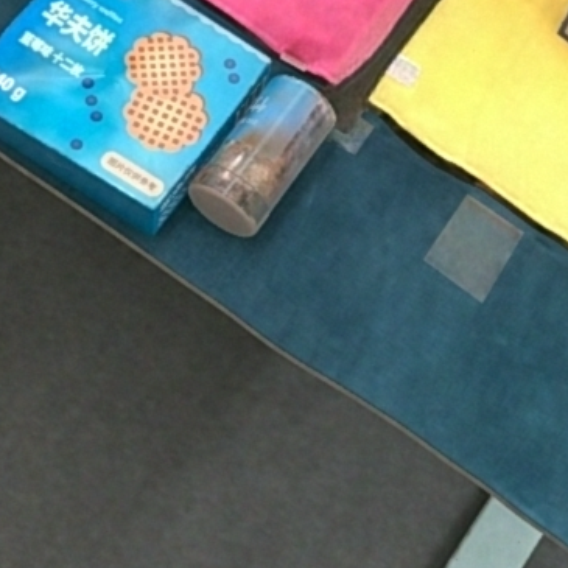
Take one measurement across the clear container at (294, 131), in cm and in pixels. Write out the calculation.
Real span ≈ 5.6 cm
Opposite edges: (243, 115), (307, 161)
Span in the image = √((307 − 243)² + (161 − 115)²) = 79 px
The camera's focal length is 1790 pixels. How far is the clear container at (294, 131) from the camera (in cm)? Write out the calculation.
Distance = focal length × real span ÷ span in the image = 1790 × 5.6 ÷ 79 = 126.9 cm
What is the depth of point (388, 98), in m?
1.36
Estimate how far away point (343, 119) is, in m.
1.35
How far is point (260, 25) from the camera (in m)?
1.36
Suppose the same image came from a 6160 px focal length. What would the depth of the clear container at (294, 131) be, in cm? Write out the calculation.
Distance = focal length × real span ÷ span in the image = 6160 × 5.6 ÷ 79 = 436.7 cm
